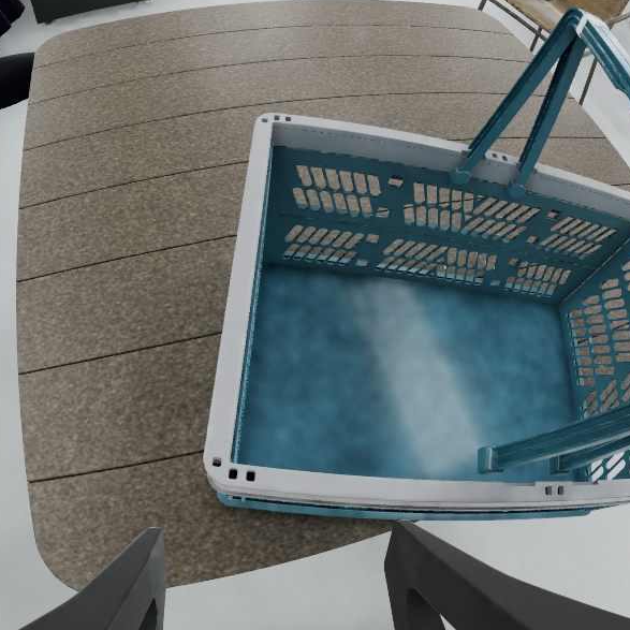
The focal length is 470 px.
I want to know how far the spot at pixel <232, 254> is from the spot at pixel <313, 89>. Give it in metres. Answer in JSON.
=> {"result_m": 0.250}
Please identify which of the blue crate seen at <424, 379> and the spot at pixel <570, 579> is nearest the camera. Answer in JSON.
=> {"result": "blue crate seen at <424, 379>"}
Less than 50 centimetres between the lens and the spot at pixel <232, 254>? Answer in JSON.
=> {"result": true}
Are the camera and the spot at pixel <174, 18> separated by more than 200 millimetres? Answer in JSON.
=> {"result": true}
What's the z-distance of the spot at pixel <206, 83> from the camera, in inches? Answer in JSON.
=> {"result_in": 18.9}
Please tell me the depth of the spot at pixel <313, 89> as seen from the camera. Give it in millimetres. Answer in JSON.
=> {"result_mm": 498}
